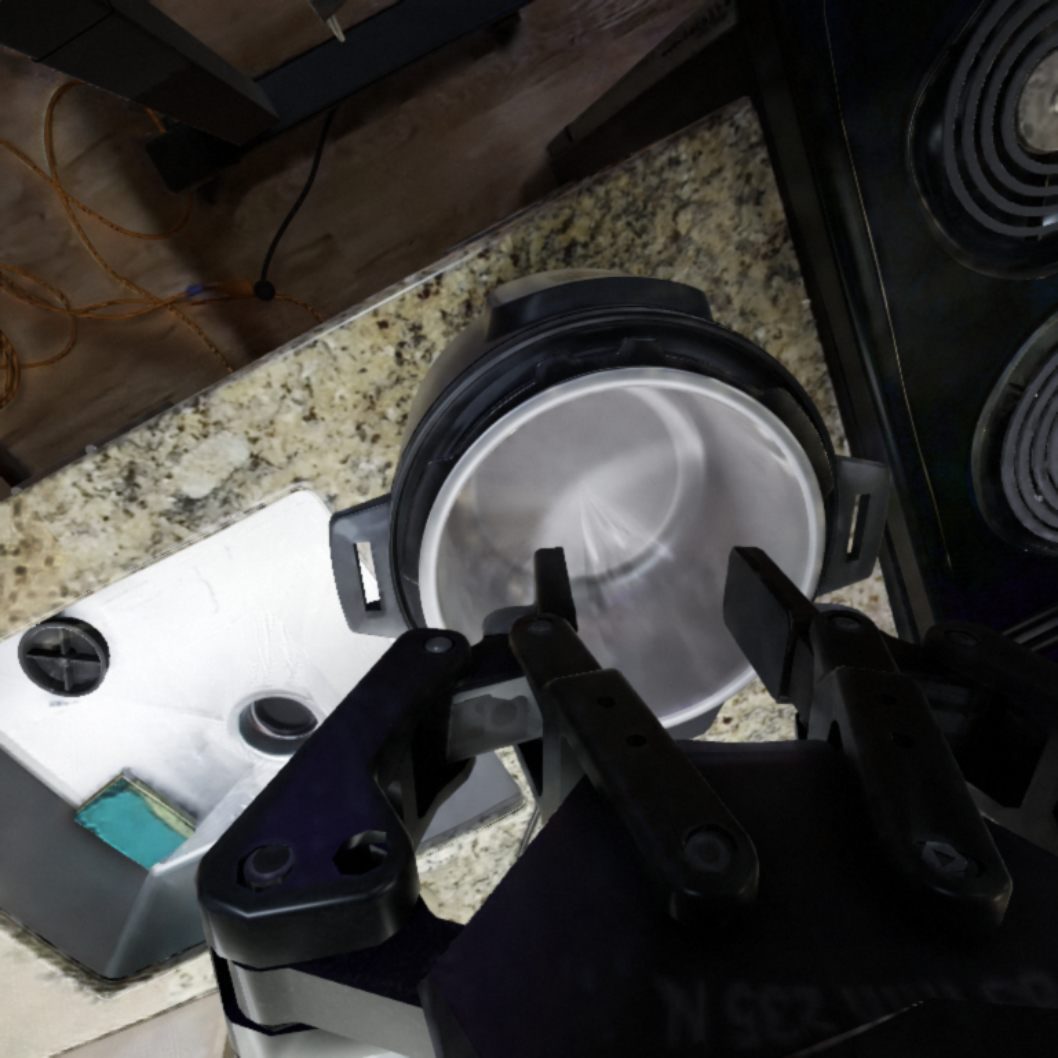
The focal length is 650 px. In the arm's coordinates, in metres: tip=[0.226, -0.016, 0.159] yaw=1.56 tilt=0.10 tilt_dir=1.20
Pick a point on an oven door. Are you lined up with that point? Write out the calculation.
Oven door: at (711, 22)
Going straight down, the gripper lands at: (530, 383)
Error right in the picture ≈ 0.132 m
Error up in the picture ≈ 0.213 m
Picture right, in the arm's axes = (cos(yaw), sin(yaw)) = (cos(1.56), sin(1.56)) = (0.011, 1.000)
Picture up, in the arm's axes = (-sin(yaw), cos(yaw)) = (-1.000, 0.011)
Move = error right × picture right + error up × picture up = 0.132 × (0.011, 1.000) + 0.213 × (-1.000, 0.011) = (-0.212, 0.134) m
Target = tip + move = (0.226, -0.016) + (-0.212, 0.134) = (0.014, 0.118) m
Distance to move = √((-0.212)² + 0.134²) = 0.251 m
Lined up (within 0.02 m)? 0.251 ≥ 0.02, so no
